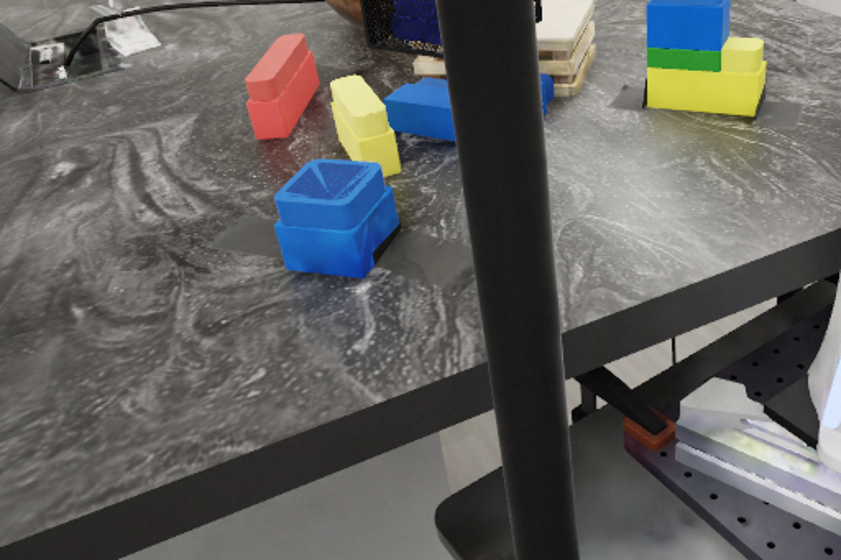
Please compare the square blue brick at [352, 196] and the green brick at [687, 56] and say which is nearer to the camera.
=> square blue brick
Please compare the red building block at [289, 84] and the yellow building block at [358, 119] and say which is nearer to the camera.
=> yellow building block
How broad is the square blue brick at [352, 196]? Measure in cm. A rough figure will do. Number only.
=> 9
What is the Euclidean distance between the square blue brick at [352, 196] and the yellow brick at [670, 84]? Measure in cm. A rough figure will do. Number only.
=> 32
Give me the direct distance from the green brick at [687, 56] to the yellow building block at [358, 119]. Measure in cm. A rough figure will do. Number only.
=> 28
